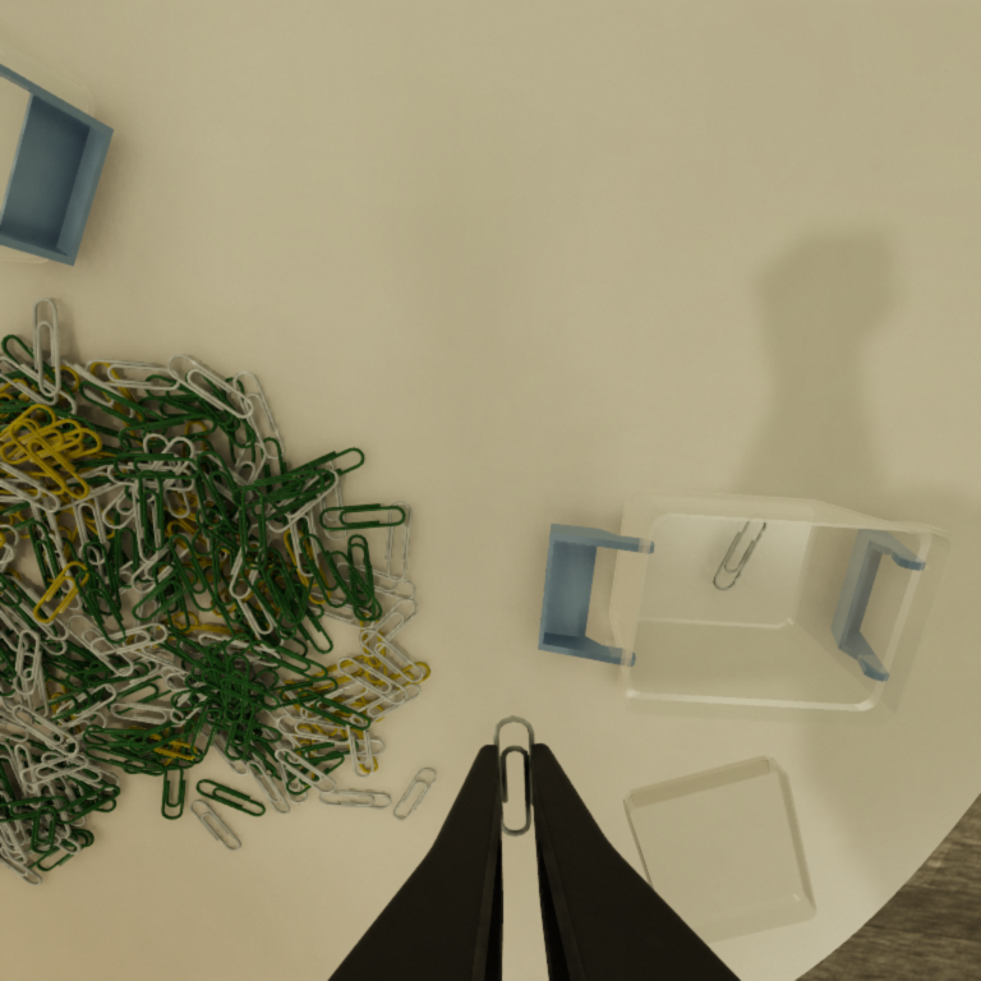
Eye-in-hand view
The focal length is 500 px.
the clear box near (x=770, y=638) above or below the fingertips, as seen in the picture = above
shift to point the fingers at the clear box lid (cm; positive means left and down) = (-9.7, 13.6)
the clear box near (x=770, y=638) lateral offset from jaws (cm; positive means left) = -9.2
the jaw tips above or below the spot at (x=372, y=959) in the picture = above
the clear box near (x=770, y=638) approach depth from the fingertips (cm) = 7.2
